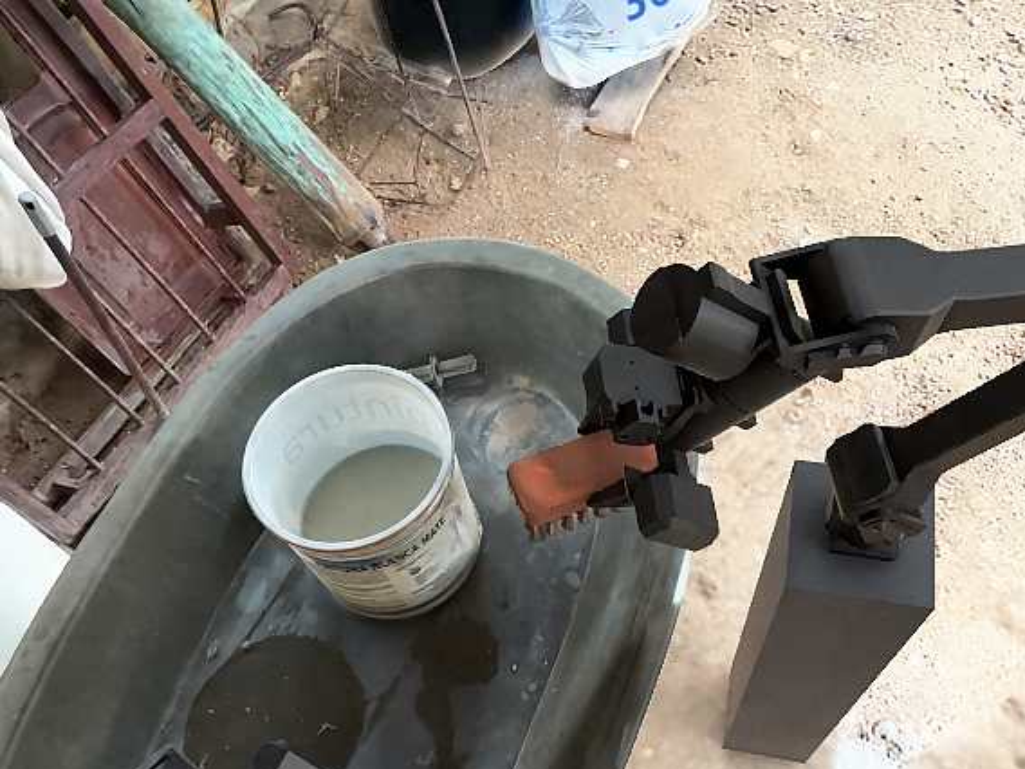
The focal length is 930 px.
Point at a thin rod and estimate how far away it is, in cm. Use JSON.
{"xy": [105, 325], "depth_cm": 161.6}
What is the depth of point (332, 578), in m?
0.813
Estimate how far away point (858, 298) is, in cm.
54.7
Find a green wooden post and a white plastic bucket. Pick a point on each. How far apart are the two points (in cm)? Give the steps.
Green wooden post: pixel (271, 127), depth: about 205.9 cm
White plastic bucket: pixel (352, 502), depth: about 90.0 cm
Gap across the image: about 87.5 cm
Depth gap = 205.9 - 90.0 = 115.9 cm
Total distance = sqrt(gap across the image^2 + depth gap^2) = sqrt(87.5^2 + 115.9^2) = 145.2 cm
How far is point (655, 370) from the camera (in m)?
0.632
